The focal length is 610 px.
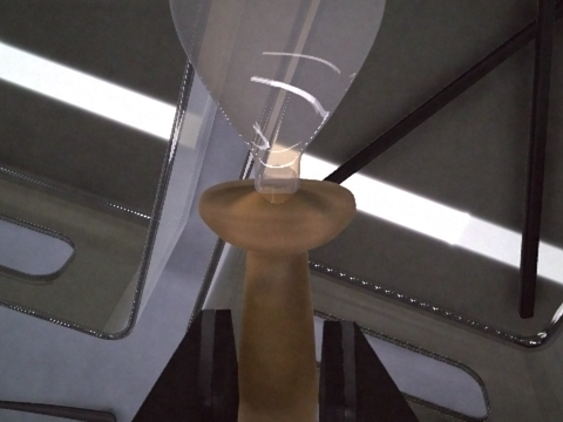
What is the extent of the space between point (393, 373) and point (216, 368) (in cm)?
20.7

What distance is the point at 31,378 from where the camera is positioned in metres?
0.34

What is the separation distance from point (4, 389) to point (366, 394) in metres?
0.30

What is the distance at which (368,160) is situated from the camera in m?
0.24

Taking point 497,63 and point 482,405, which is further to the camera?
point 482,405

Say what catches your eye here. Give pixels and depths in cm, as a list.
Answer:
- spoon (290,53): 8.9 cm

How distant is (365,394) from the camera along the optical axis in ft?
0.35

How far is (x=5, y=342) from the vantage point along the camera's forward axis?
32.7 cm

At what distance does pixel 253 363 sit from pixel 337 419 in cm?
2.2

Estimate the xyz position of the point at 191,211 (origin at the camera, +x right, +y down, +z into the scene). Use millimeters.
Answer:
(-40, 0, 272)

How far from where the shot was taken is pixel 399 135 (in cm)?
23.0

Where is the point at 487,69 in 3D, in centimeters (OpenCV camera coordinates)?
(7.3, -5.0, 21.5)

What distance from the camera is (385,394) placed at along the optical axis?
0.11 meters

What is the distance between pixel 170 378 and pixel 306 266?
0.104 ft

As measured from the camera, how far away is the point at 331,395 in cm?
11.0

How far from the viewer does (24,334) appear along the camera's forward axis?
32.2 centimetres

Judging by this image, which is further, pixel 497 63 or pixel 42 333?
pixel 42 333

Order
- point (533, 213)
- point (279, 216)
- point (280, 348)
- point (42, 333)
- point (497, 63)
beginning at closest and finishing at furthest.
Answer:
1. point (279, 216)
2. point (280, 348)
3. point (497, 63)
4. point (533, 213)
5. point (42, 333)
